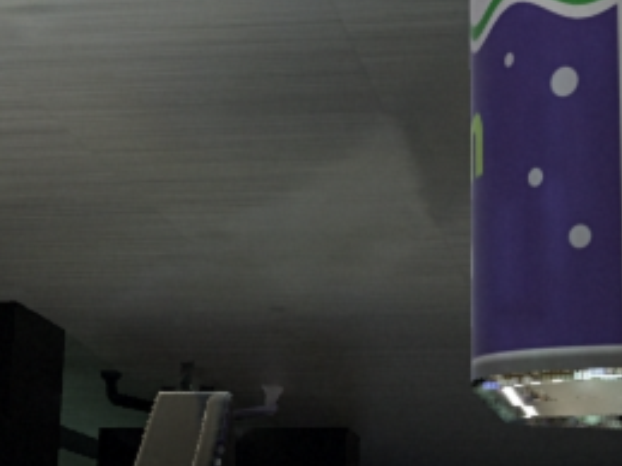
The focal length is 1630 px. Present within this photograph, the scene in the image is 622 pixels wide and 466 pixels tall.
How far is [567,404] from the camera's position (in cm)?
22.2

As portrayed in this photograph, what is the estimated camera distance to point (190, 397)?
0.155m

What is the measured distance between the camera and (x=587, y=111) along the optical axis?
0.731 feet

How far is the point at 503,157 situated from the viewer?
0.763 ft

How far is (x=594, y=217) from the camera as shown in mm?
220

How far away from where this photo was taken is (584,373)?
0.218 m

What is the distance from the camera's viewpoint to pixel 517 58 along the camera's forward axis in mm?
232
